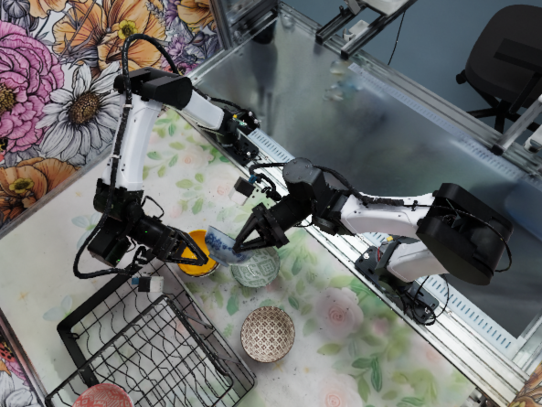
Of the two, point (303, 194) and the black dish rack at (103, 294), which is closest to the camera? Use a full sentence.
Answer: Of point (303, 194) and the black dish rack at (103, 294), the one in front from the camera's view is point (303, 194).
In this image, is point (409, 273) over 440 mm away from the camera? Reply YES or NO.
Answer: YES
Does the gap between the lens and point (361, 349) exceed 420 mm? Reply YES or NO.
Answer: YES
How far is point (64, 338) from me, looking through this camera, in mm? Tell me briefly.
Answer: The camera is separated from point (64, 338) by 878 mm.
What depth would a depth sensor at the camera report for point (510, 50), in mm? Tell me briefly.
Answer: Measured from the camera, point (510, 50) is 1257 mm away.
